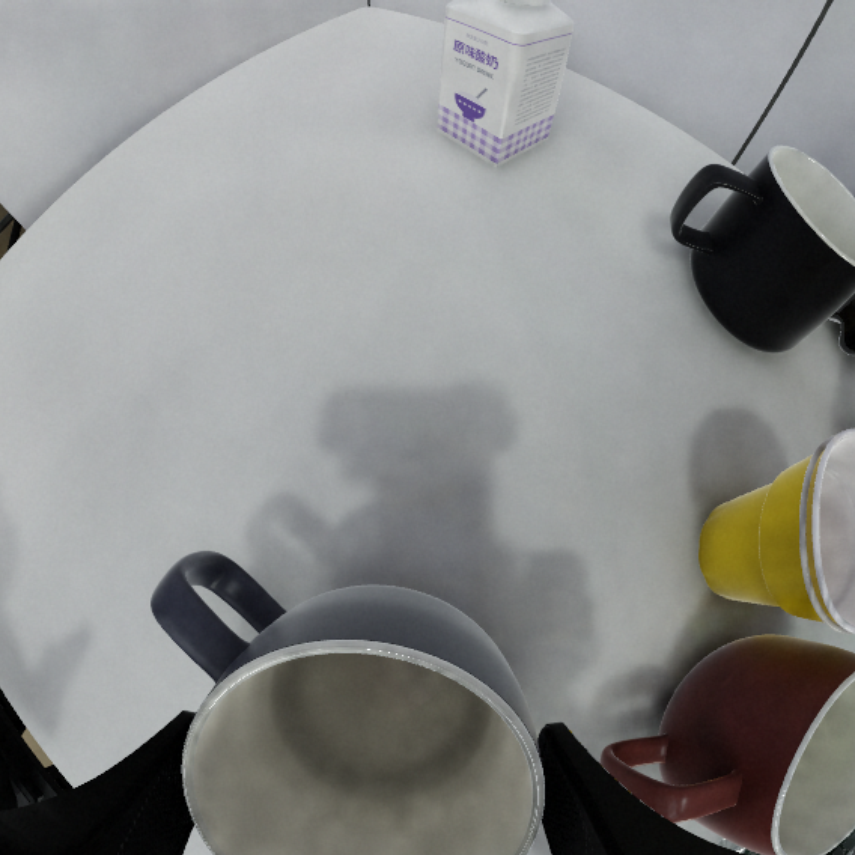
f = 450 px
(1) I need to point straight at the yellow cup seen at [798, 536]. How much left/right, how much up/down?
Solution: Right by 13.7 centimetres and up by 4.9 centimetres
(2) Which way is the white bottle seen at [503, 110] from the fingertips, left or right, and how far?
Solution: Right by 6.3 centimetres
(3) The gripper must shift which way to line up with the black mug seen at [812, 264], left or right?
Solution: Right
